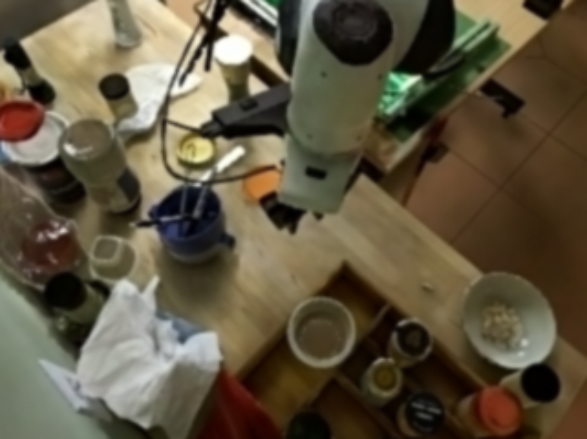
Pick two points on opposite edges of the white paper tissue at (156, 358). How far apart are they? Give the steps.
True size ≈ 14.9 cm
Opposite edges: (95, 324), (210, 388)
Apparent size = √((210 − 95)² + (388 − 324)²) = 132 px
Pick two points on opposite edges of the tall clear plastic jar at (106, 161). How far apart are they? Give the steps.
True size ≈ 7.7 cm
Opposite edges: (78, 179), (125, 150)
Apparent size = √((125 − 78)² + (179 − 150)²) = 55 px
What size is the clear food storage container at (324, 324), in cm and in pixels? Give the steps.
True size ≈ 9.5 cm
Opposite edges: (320, 298), (320, 367)
Apparent size = 367 − 298 = 69 px
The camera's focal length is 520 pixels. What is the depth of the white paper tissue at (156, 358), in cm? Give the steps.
Depth = focal length × true size / apparent size = 520 × 14.9 / 132 = 58.7 cm
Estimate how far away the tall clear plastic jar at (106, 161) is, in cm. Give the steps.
Depth = focal length × true size / apparent size = 520 × 7.7 / 55 = 72.8 cm
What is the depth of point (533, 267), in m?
1.832
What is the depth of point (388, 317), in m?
0.812
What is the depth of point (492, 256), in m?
1.846
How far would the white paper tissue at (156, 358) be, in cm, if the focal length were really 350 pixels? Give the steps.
Depth = focal length × true size / apparent size = 350 × 14.9 / 132 = 39.5 cm
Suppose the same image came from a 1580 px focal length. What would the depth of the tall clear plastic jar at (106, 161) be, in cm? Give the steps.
Depth = focal length × true size / apparent size = 1580 × 7.7 / 55 = 221.2 cm
